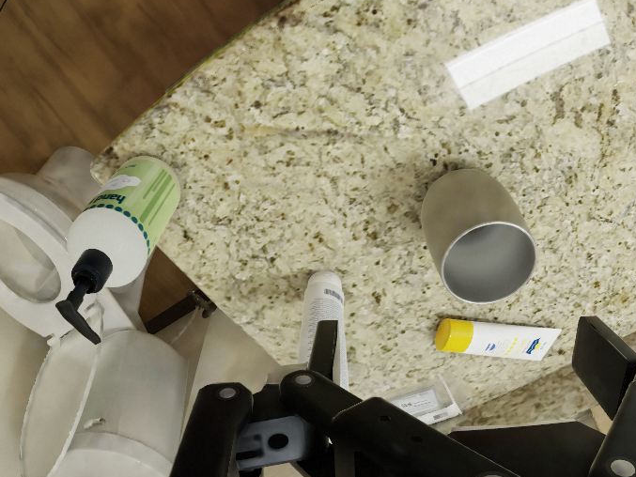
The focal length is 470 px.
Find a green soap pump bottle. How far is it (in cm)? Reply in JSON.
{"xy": [127, 203], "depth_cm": 31.7}
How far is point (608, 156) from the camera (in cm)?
41.7
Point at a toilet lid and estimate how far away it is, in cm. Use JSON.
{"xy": [44, 418], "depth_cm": 87.9}
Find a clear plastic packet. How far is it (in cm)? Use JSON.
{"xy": [439, 391], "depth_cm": 61.8}
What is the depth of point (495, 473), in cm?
7.4
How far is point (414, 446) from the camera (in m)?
0.083
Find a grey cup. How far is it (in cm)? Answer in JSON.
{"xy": [485, 230], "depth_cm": 44.2}
